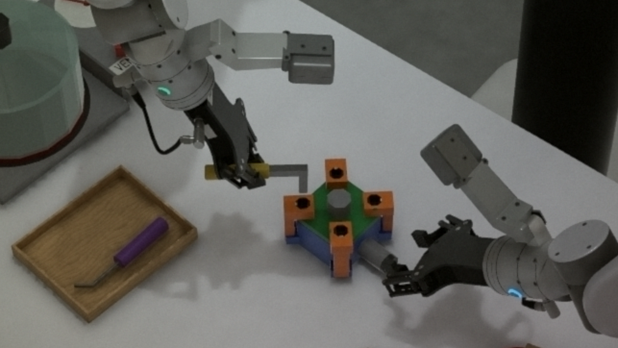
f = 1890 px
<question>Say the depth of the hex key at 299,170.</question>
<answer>Somewhere near 1.88 m.</answer>
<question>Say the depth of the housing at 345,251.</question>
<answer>Somewhere near 1.90 m.</answer>
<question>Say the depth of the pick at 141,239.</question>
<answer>Somewhere near 1.95 m.</answer>
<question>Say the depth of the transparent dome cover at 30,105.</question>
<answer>Somewhere near 1.96 m.</answer>
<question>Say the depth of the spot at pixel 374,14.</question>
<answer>Somewhere near 3.17 m.</answer>
